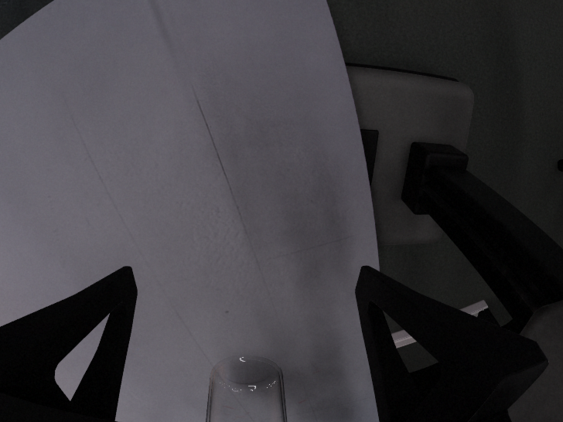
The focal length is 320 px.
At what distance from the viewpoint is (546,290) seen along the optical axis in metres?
0.322

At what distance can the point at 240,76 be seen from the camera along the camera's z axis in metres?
0.191

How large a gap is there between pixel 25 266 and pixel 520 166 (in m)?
1.433

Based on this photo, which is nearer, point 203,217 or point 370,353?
point 370,353

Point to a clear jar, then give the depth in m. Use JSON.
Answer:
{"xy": [230, 404], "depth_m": 0.261}

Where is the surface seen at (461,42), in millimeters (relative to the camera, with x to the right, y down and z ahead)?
(562, -505, 783)

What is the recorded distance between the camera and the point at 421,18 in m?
0.745

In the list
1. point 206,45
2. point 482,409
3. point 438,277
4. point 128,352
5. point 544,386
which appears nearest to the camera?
point 482,409

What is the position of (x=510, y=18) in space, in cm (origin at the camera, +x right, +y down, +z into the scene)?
(78.2, -62.5, 74.2)

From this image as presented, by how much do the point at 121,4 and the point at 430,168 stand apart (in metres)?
0.673

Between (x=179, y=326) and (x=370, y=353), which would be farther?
(x=179, y=326)

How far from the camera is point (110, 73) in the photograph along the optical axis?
6.97 inches

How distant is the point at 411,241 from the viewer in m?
0.873

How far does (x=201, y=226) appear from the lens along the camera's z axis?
24.0 cm

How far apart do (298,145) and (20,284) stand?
1.030 ft

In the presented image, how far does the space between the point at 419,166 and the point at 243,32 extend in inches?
24.27

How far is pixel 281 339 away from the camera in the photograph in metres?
0.313

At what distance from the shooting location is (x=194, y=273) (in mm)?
261
